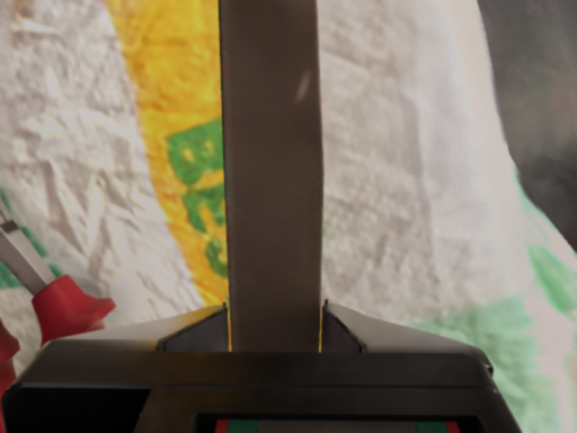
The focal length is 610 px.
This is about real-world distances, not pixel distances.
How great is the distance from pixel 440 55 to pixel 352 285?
3.49 inches

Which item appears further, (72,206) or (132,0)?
(72,206)

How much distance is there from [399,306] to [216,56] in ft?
0.38

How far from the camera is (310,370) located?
0.274 feet

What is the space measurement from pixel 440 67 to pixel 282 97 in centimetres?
8.4

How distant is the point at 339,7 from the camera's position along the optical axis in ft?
0.65

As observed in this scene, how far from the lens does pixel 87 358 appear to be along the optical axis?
8.7 centimetres

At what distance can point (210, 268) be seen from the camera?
0.23m

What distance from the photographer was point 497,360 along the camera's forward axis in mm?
241

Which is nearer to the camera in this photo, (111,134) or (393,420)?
(393,420)

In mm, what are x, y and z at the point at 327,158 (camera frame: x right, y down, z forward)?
(14, -20, 213)

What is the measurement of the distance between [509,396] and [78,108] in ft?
0.66

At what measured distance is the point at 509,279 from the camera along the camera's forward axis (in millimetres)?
227

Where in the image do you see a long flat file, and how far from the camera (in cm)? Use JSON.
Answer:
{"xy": [258, 197], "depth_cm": 14.8}

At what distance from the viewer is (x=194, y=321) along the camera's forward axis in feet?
0.40

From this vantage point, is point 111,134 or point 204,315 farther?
point 111,134

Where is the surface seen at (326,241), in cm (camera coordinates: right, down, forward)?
(1.4, 0.9, 22.4)

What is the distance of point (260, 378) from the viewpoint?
8.2 cm
